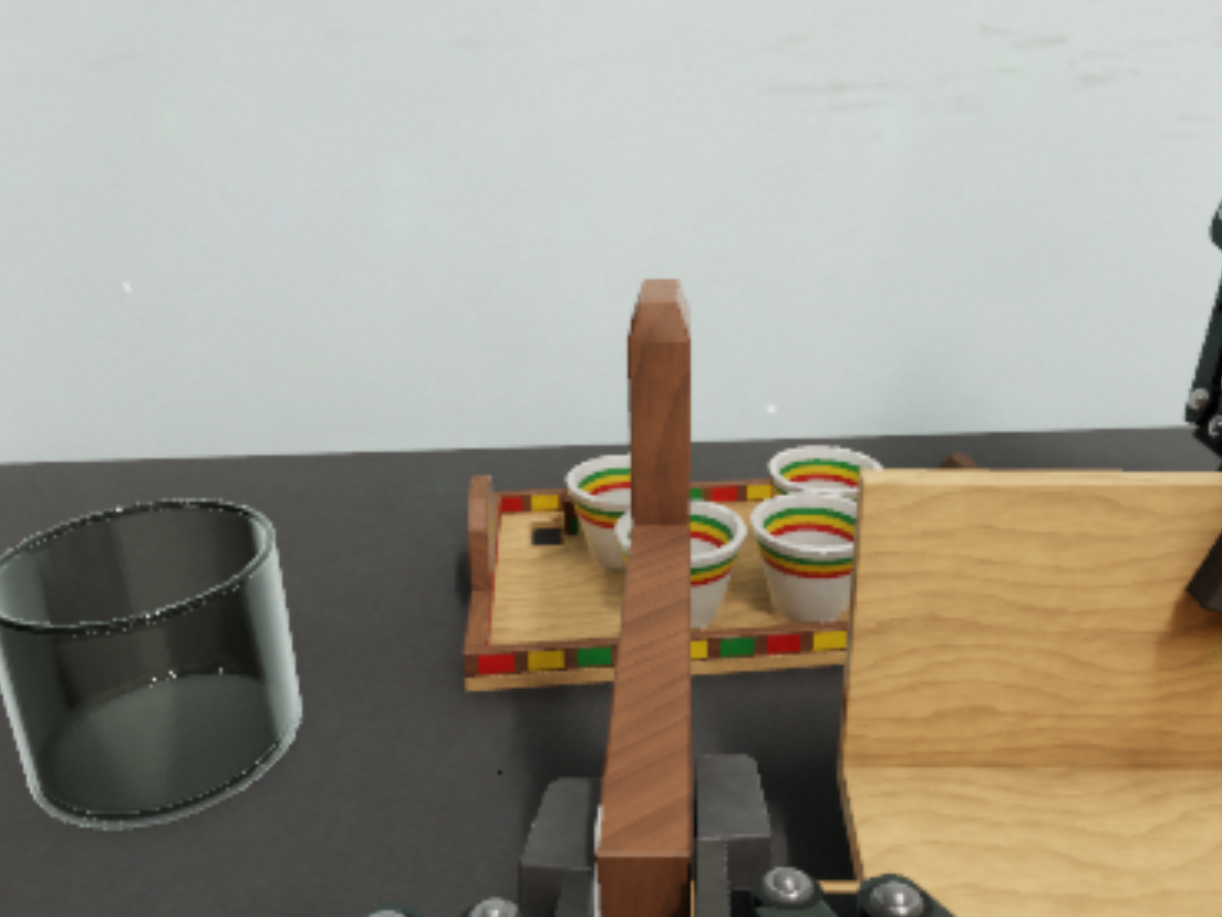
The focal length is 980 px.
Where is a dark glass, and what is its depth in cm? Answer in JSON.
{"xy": [177, 696], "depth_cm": 22.4}
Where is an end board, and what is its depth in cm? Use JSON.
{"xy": [659, 599], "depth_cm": 14.5}
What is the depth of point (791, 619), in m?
0.309
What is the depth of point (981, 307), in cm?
47.5
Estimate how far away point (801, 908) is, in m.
0.090
